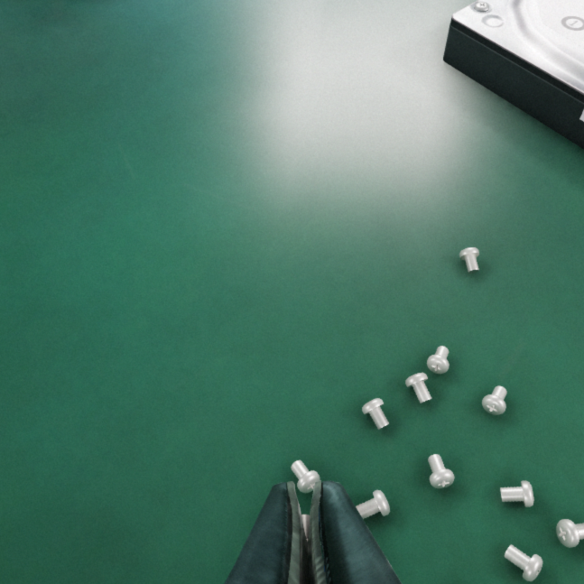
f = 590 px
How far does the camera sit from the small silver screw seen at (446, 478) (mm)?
129 millimeters
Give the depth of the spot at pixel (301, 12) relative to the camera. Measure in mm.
245 millimeters
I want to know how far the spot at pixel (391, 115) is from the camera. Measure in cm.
20.5 centimeters
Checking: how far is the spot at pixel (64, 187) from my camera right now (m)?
0.193 meters
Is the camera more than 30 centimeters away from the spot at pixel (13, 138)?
Nope
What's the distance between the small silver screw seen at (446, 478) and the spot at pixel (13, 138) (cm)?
18.0 centimeters
